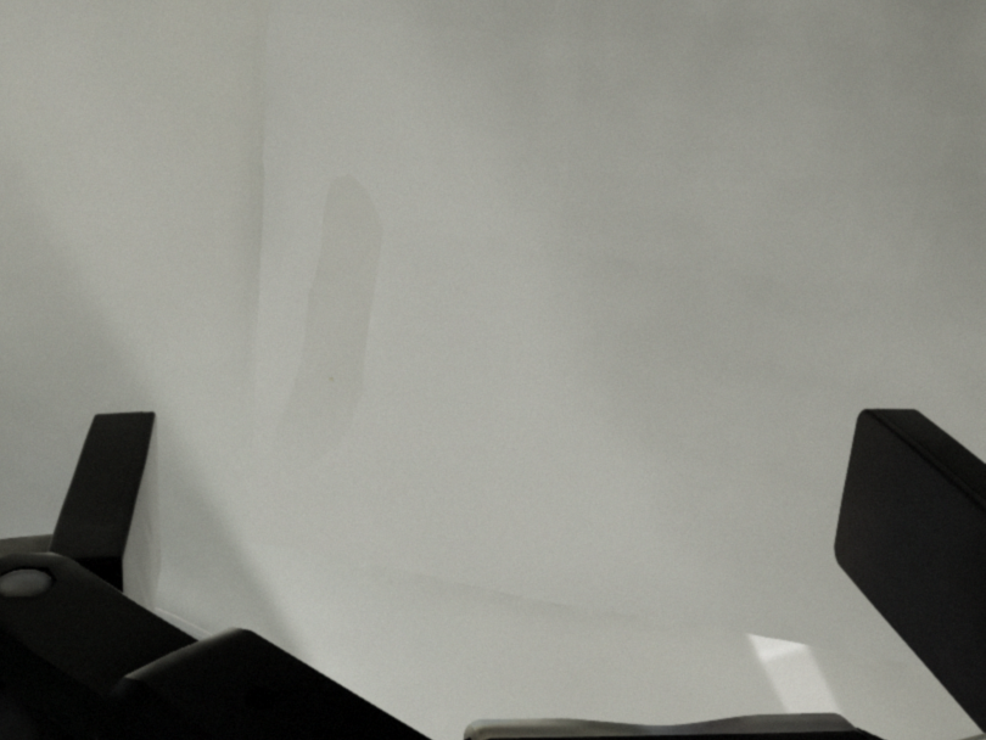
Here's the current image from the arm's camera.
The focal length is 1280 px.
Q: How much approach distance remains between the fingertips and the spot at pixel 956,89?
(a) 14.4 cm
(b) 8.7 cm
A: b
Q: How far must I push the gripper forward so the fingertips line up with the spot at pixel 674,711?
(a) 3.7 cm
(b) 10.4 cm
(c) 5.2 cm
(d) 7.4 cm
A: b
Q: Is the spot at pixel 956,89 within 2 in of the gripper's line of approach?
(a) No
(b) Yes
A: a
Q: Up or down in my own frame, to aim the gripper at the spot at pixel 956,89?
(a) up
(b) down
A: a
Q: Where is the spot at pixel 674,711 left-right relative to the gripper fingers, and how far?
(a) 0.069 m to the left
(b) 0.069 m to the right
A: b
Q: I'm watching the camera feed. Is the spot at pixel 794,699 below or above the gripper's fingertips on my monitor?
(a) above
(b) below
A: b
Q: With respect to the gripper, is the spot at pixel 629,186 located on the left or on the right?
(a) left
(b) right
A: b
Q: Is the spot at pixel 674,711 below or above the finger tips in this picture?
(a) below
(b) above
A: a
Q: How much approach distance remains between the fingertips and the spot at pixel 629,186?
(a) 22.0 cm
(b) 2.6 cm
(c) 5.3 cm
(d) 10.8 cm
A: d
